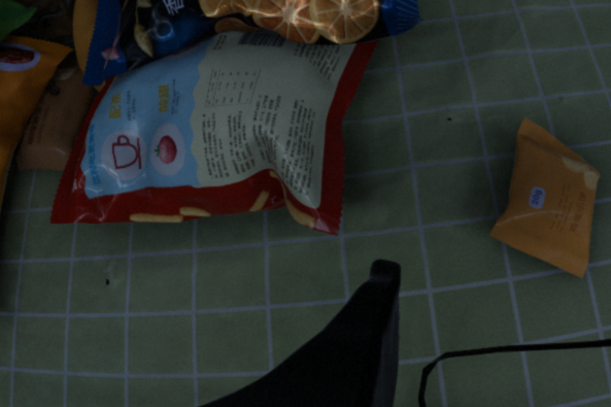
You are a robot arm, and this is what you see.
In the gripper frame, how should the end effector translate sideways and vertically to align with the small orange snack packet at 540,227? Aligning the claw with the small orange snack packet at 540,227 in the gripper's own frame takes 24 mm to the right and 67 mm down.
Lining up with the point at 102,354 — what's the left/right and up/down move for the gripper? Centering the claw on the point at 102,354 means moving it 238 mm to the left and 150 mm down.
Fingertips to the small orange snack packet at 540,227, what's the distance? The small orange snack packet at 540,227 is located 180 mm from the end effector's fingertips.
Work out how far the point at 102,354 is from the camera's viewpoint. From where the picture was taken, the point at 102,354 is about 294 mm away.
